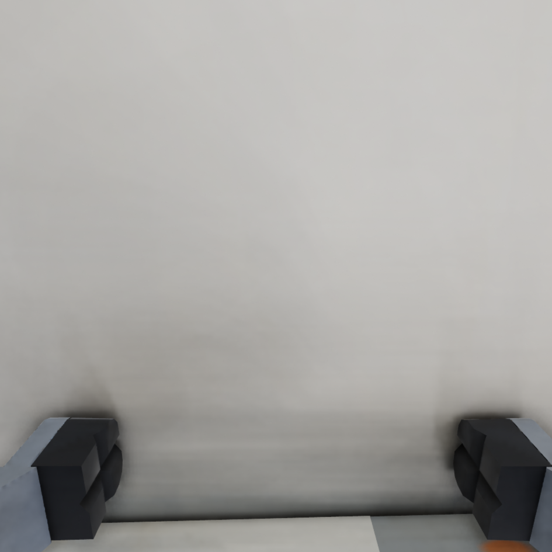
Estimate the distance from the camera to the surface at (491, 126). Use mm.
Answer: 77 mm.
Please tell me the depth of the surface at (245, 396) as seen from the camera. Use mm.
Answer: 94 mm.
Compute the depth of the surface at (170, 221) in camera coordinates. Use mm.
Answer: 83 mm.
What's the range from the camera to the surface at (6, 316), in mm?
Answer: 89 mm.
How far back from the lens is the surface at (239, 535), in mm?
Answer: 97 mm.
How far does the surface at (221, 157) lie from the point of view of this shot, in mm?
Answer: 80 mm.
